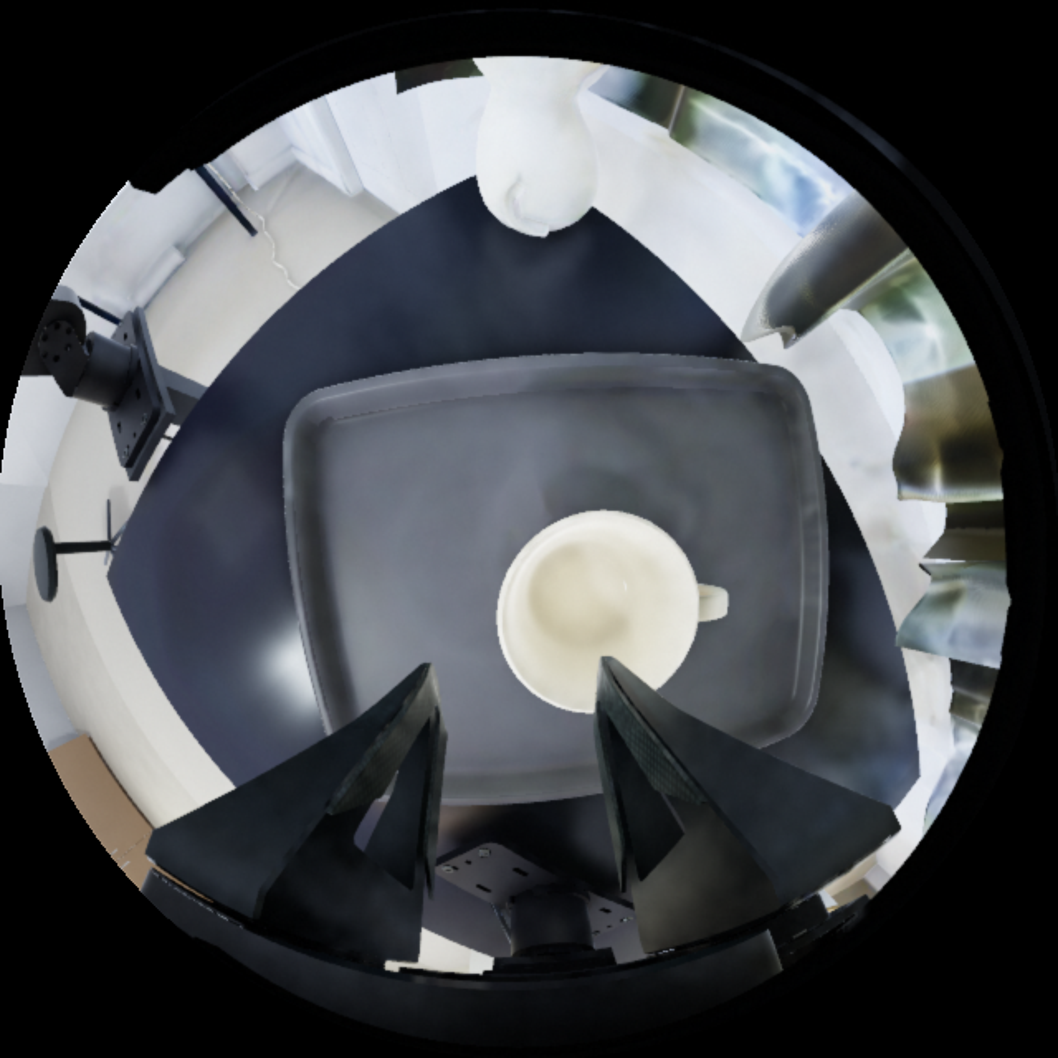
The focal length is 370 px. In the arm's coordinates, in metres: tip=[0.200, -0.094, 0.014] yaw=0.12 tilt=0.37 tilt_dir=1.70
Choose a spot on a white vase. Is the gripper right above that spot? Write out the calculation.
White vase: pixel (546, 161)
Spot straight below the gripper: (515, 614)
Error right in the picture ≈ 0.028 m
Error up in the picture ≈ 0.263 m
Picture right, in the arm's axes = (cos(yaw), sin(yaw)) = (cos(0.12), sin(0.12)) = (0.993, 0.120)
Picture up, in the arm's axes = (-sin(yaw), cos(yaw)) = (-0.120, 0.993)
Move = error right · picture right + error up · picture up = 0.028 · (0.993, 0.120) + 0.263 · (-0.120, 0.993) = (-0.004, 0.265) m
New position = tip + move = (0.200, -0.094) + (-0.004, 0.265) = (0.196, 0.171) m
Length of the move = √((-0.004)² + 0.265²) = 0.265 m
Lined up (within 0.02 m)? 0.265 ≥ 0.02, so no
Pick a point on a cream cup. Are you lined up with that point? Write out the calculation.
Cream cup: pixel (624, 582)
Spot straight below the gripper: (515, 614)
Error right in the picture ≈ 0.063 m
Error up in the picture ≈ 0.007 m
Picture right, in the arm's axes = (cos(yaw), sin(yaw)) = (cos(0.12), sin(0.12)) = (0.993, 0.120)
Picture up, in the arm's axes = (-sin(yaw), cos(yaw)) = (-0.120, 0.993)
Move = error right · picture right + error up · picture up = 0.063 · (0.993, 0.120) + 0.007 · (-0.120, 0.993) = (0.062, 0.015) m
New position = tip + move = (0.200, -0.094) + (0.062, 0.015) = (0.262, -0.079) m
Length of the move = √(0.062² + 0.015²) = 0.064 m
Lined up (within 0.02 m)? 0.064 ≥ 0.02, so no
